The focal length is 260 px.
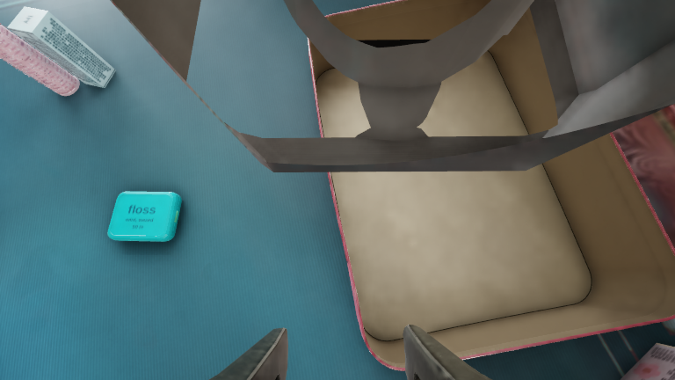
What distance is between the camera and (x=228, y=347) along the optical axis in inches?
7.68

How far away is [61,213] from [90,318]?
0.327 ft

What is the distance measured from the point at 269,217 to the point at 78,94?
0.810 feet

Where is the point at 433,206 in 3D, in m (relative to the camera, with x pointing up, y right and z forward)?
(-0.014, 0.081, 0.219)

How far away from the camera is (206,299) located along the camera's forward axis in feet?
0.68

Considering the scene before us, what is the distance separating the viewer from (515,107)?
0.24 metres

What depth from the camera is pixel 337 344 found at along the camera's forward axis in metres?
0.19

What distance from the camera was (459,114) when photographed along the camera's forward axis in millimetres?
243

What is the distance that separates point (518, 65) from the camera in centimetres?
23.3

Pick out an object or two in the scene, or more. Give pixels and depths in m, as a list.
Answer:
- teal dental floss case (143,210): 0.216 m
- light blue carton (40,25): 0.211 m

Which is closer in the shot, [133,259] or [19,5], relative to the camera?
[133,259]

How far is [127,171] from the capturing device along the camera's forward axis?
0.24 m

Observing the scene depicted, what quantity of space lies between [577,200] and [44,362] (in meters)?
0.42

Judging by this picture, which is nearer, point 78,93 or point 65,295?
point 65,295

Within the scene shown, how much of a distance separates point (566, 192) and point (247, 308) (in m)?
0.27

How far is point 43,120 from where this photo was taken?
26.2cm

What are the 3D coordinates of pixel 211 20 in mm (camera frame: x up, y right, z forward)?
(189, -141, 291)

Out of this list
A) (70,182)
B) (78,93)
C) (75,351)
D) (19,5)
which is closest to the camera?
(75,351)
